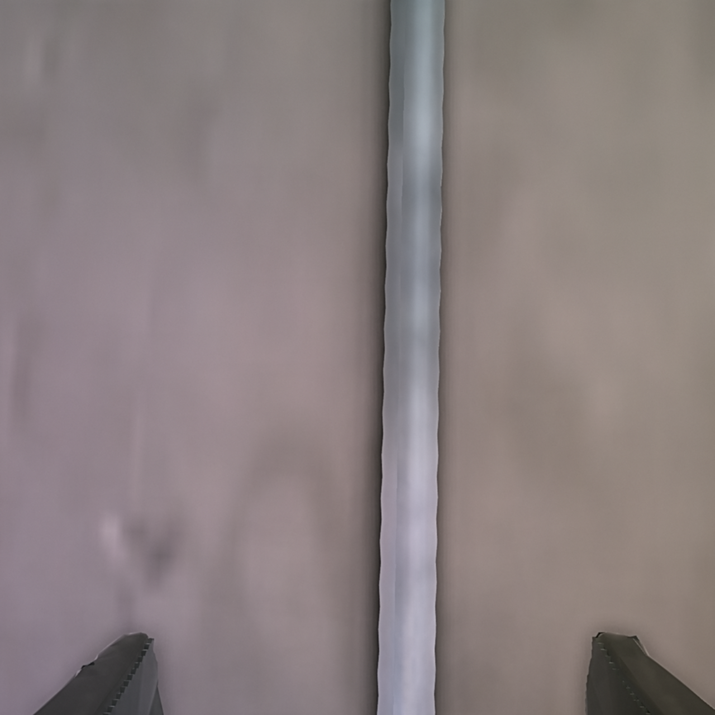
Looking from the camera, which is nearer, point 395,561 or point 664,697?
point 664,697

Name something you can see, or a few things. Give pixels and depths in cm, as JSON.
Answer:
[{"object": "single long rebar", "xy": [415, 463], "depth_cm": 10.2}]

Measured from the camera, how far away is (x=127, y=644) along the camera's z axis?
8.6cm

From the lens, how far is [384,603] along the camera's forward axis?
10.3 centimetres

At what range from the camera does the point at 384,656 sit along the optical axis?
0.102m

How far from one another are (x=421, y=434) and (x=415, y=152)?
0.131 ft

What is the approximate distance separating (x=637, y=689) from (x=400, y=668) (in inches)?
1.33

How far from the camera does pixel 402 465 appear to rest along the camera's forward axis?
10.2cm

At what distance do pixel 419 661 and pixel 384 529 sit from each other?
18 millimetres

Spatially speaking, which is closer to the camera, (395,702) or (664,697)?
(664,697)

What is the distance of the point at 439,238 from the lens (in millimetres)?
106

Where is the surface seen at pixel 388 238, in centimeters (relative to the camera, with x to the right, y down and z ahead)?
(0.4, -1.7, 10.7)

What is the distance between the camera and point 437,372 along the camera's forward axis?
0.343 ft

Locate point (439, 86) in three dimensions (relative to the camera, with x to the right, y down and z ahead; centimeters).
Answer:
(1.2, -3.9, 10.7)

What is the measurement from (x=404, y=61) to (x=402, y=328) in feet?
0.126

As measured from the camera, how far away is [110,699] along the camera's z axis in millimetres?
75

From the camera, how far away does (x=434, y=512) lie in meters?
0.103
